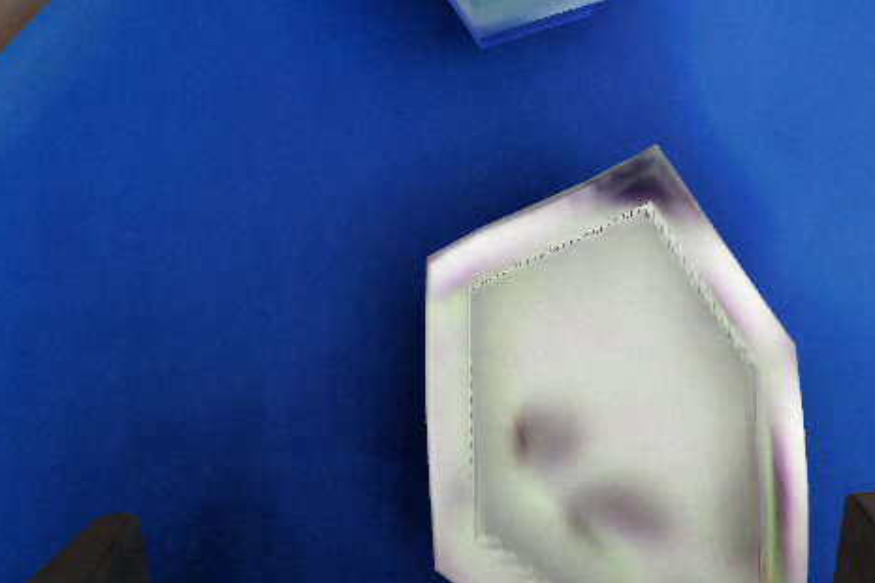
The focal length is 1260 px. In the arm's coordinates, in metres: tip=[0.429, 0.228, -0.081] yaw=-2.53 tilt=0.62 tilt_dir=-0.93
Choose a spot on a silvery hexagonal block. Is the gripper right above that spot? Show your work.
Silvery hexagonal block: at (642, 375)
Where the gripper would land: (494, 531)
Offset right in the image ≈ 0.015 m
Offset up in the image ≈ 0.014 m
Image right, in the arm's axes = (cos(yaw), sin(yaw)) = (cos(-2.53), sin(-2.53)) = (-0.819, -0.574)
Image up, in the arm's axes = (-sin(yaw), cos(yaw)) = (0.574, -0.819)
Move = offset right × image right + offset up × image up = 0.015 × (-0.819, -0.574) + 0.014 × (0.574, -0.819) = (-0.004, -0.020) m
Goal = tip + move = (0.429, 0.228) + (-0.004, -0.020) = (0.425, 0.208) m
Length of the move = √((-0.004)² + (-0.020)²) = 0.02040 m
Lined up (within 0.02 m)? 0.02040 ≥ 0.02, so no
